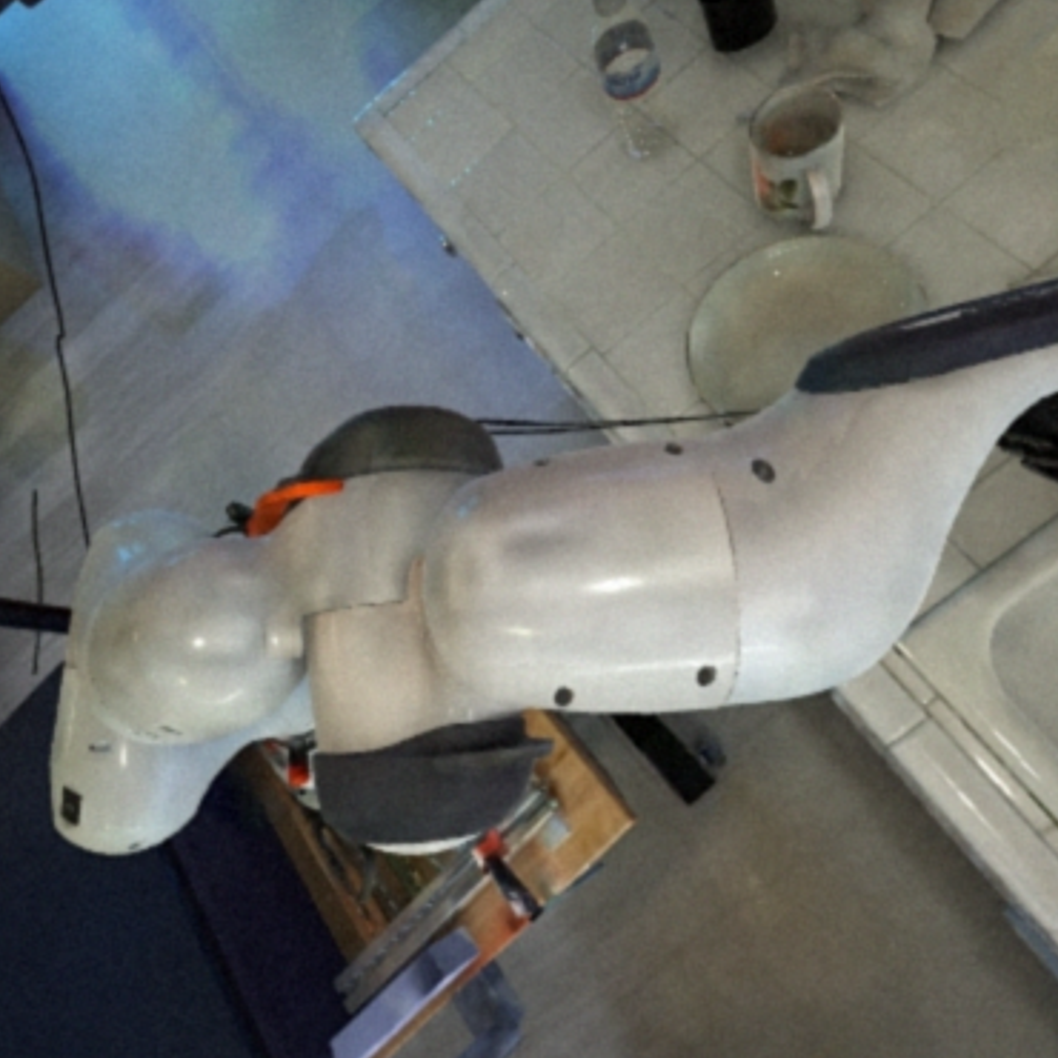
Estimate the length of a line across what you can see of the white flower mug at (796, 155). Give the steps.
Actual span ≈ 8.4 cm
Endpoints: (752, 155), (842, 155)
Span in the image = 842 - 752 = 90 px
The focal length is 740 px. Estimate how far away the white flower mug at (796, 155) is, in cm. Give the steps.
Depth = focal length × actual span / span in the image = 740 × 8.4 / 90 = 69.1 cm
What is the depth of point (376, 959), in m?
0.81
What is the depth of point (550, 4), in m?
0.98
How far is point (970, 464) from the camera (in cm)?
26.5
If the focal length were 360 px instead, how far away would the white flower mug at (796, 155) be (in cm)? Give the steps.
Depth = focal length × actual span / span in the image = 360 × 8.4 / 90 = 33.6 cm
